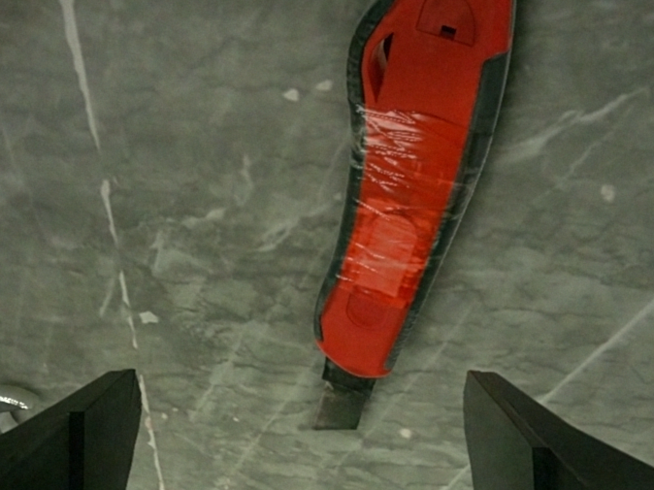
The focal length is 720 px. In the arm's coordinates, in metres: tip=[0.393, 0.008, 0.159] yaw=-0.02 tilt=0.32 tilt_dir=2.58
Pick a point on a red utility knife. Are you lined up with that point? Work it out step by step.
Red utility knife: pixel (418, 209)
Where the gripper would land: (385, 179)
Offset right in the picture ≈ 0.009 m
Offset up in the picture ≈ -0.009 m
Picture right, in the arm's axes = (cos(yaw), sin(yaw)) = (cos(-0.02), sin(-0.02)) = (1.000, -0.020)
Picture up, in the arm's axes = (-sin(yaw), cos(yaw)) = (0.020, 1.000)
Move = offset right × picture right + offset up × picture up = 0.009 × (1.000, -0.020) + (-0.009) × (0.020, 1.000) = (0.009, -0.009) m
Target = tip + move = (0.393, 0.008) + (0.009, -0.009) = (0.402, -0.001) m
Length of the move = √(0.009² + (-0.009)²) = 0.013 m
Lined up (within 0.02 m)? 0.013 < 0.02, so yes
